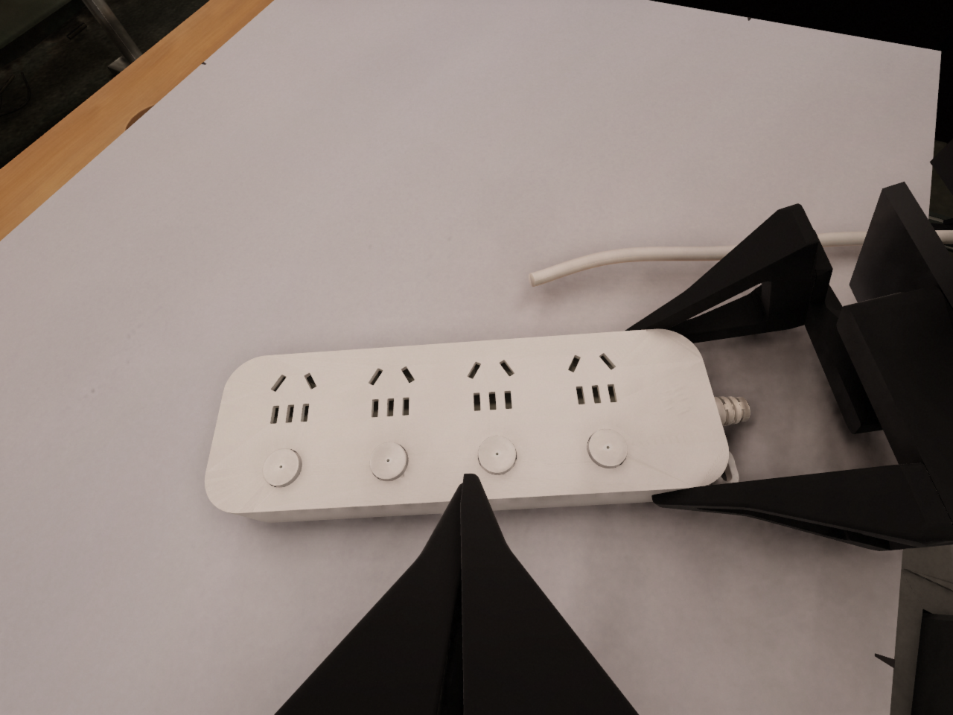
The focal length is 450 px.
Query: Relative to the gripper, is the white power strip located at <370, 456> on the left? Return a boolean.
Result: True
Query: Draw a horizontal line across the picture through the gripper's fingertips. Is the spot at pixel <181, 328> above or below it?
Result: Above.
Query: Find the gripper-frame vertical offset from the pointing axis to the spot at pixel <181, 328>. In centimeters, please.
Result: 1.7 cm down.
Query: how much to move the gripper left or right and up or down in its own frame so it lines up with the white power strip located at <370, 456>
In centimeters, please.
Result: 4.0 cm left; 3.2 cm down.
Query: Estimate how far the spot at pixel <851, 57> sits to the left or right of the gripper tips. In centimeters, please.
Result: 25.6 cm right.
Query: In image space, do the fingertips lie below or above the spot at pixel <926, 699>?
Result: Above.
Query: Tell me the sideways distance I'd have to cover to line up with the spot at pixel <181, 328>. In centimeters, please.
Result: 16.2 cm left.
